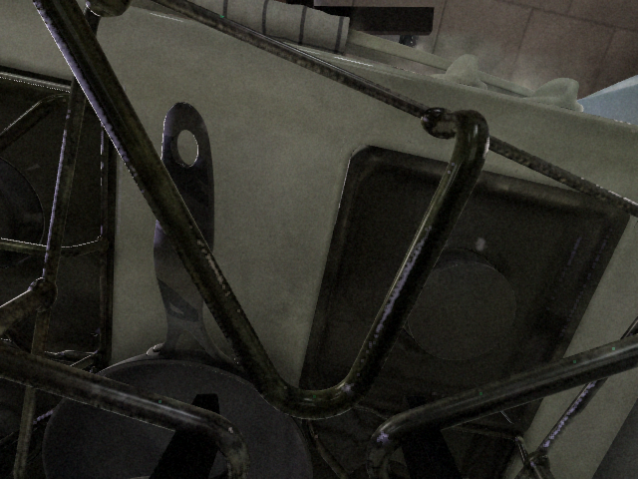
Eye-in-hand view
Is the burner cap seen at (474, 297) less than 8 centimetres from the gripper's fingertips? No.
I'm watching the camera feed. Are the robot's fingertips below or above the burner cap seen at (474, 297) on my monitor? Below.
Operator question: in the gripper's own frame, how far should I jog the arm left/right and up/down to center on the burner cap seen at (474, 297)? Right 12.6 centimetres, then down 1.4 centimetres.
